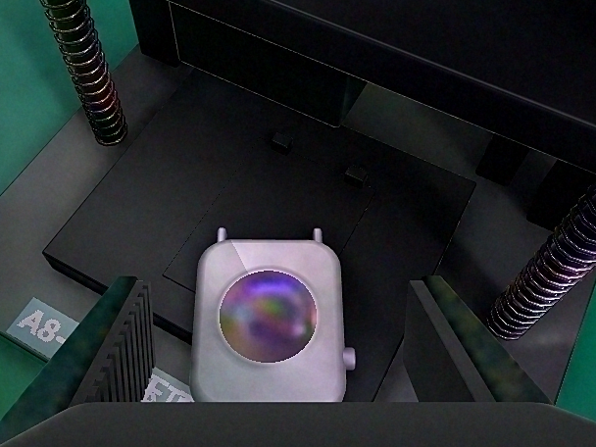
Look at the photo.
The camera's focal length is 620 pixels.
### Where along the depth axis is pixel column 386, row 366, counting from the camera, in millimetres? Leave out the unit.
158

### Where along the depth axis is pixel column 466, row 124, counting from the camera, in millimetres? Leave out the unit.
212

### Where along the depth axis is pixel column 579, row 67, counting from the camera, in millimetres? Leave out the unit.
96

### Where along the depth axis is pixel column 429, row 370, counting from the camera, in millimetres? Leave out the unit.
117

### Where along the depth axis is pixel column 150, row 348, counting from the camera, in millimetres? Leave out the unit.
132

